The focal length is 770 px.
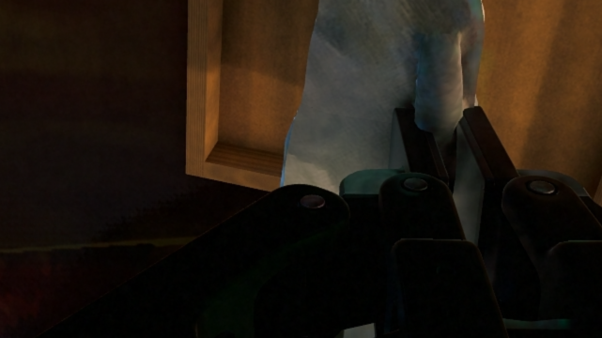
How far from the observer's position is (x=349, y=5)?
161 millimetres

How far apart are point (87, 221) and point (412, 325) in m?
0.315

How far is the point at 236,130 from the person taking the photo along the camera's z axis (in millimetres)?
324

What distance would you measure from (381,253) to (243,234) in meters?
0.023

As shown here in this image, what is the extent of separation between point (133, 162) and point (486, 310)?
0.282 metres

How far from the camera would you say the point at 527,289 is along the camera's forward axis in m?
0.130

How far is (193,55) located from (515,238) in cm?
18.6

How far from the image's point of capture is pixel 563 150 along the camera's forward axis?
295mm

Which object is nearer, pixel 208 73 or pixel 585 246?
pixel 585 246

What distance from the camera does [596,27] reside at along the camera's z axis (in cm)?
26.7

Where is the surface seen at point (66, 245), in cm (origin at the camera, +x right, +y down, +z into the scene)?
(-12.0, 3.9, 39.4)

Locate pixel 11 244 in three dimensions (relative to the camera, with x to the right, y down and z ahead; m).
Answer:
(-0.151, 0.039, 0.403)

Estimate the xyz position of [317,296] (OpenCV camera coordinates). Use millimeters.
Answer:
(3, 20, 122)

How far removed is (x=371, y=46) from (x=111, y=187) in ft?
0.763

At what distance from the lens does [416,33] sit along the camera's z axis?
0.522ft

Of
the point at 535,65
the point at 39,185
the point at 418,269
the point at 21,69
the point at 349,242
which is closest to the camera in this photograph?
the point at 418,269

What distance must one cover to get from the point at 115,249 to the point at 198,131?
110 millimetres

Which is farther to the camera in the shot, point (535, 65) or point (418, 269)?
point (535, 65)

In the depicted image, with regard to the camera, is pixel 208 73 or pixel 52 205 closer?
pixel 208 73

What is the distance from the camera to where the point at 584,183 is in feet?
0.984

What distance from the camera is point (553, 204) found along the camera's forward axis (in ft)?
0.401

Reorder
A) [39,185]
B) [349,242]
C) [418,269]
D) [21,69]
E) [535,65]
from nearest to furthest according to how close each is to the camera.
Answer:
[418,269] → [349,242] → [535,65] → [21,69] → [39,185]

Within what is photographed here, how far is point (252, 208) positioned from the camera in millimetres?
121
